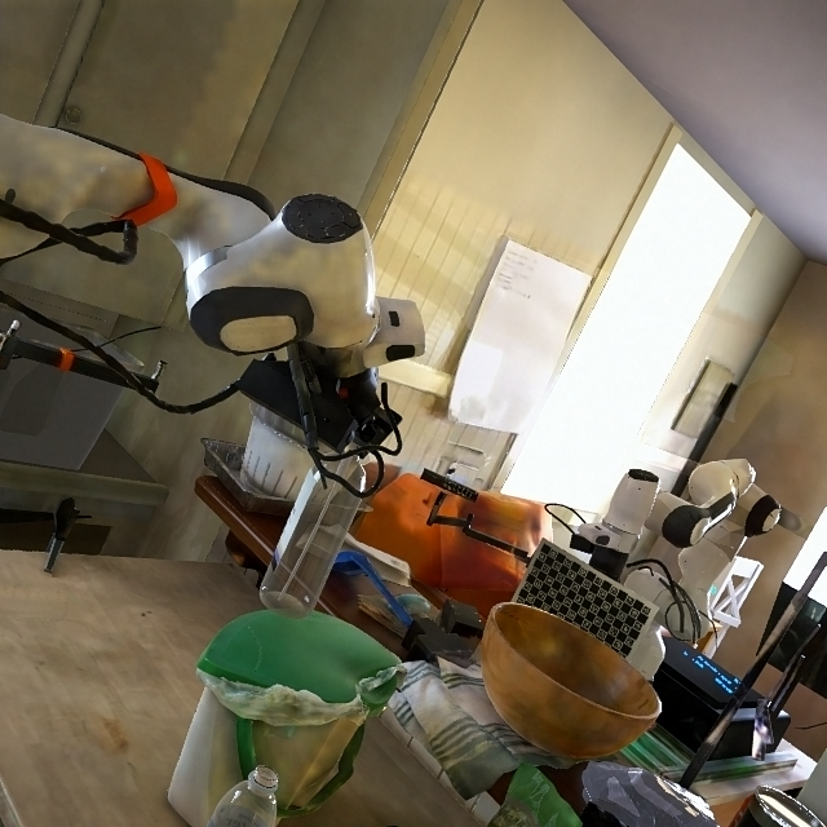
With the gripper opened to 20 cm, will the wooden bowl at pixel (614, 701) fit between the fingers? True or false?
=> false
Find the distance between the soap dispenser bottle at pixel (295, 586) and the pan at pixel (220, 452). (in cm)
=> ~80.0 cm
